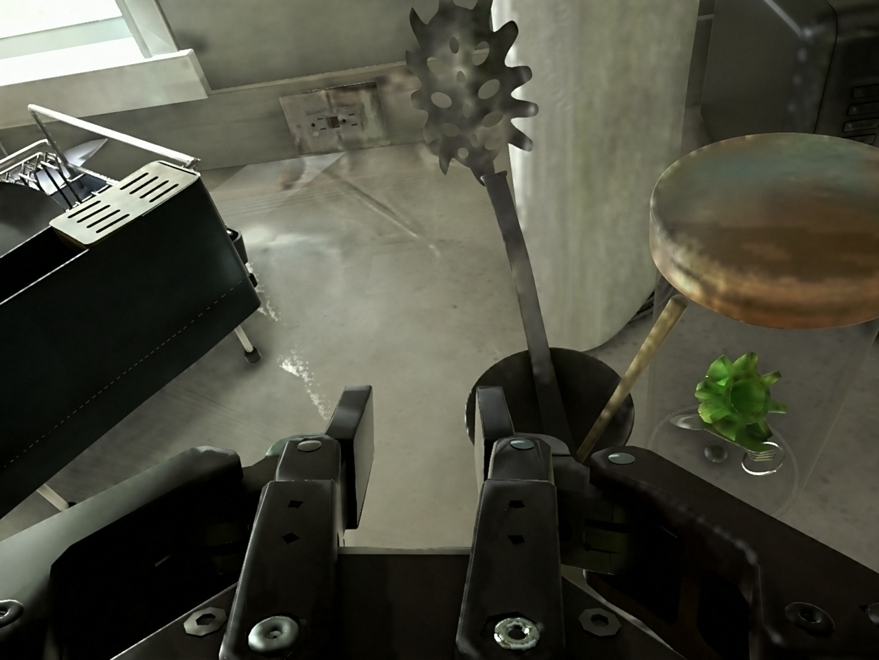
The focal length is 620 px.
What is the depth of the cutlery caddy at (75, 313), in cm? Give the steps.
Real size ~ 14.6 cm
Edge pixels: (24, 241), (140, 404)
Apparent size = sqrt((140 - 24)**2 + (404 - 241)**2) = 200 px
Distance from the camera = focal length * real size / apparent size = 620 * 14.6 / 200 = 45.3 cm
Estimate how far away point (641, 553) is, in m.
0.12
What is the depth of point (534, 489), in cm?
9.7
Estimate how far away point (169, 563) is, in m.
0.11
